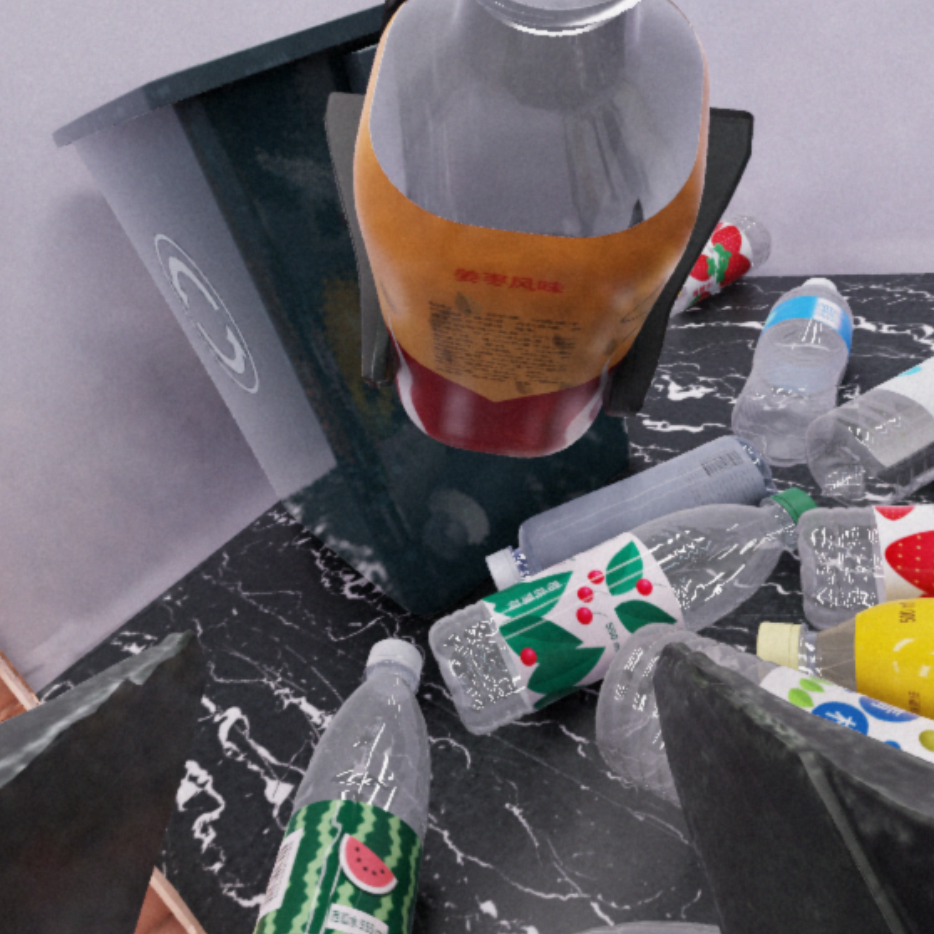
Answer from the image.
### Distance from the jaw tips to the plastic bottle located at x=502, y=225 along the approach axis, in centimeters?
3.5 cm

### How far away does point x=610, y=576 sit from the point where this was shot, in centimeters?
39.5 cm

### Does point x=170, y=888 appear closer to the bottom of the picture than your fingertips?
yes

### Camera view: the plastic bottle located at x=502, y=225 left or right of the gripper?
right

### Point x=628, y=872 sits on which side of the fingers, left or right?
right

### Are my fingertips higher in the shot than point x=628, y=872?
yes

